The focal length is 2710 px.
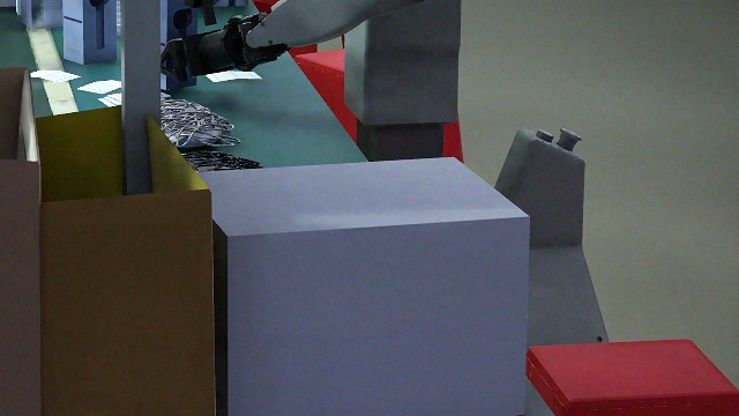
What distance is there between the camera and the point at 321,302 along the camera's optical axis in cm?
281.8

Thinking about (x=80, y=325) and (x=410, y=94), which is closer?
(x=80, y=325)

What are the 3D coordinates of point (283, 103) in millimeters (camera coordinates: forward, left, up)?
(4327, 137, 167)

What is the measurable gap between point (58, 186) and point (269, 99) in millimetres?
1348

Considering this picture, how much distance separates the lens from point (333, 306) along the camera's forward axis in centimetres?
282.3

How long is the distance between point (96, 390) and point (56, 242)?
0.526ft

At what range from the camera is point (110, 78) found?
4.490 meters

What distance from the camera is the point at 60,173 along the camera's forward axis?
9.907 ft

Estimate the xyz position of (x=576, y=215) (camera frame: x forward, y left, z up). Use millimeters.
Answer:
(4503, -344, -12)

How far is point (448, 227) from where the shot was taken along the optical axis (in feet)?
9.302

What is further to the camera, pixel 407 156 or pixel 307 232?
pixel 407 156

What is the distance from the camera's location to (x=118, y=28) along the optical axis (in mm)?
4808

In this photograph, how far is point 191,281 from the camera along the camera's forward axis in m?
2.723

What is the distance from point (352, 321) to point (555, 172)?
168.4cm

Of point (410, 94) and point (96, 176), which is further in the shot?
point (410, 94)

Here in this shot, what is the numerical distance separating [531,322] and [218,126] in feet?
2.158

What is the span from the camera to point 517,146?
14.770 ft

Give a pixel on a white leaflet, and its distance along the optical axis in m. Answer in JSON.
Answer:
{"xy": [61, 75], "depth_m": 4.485}
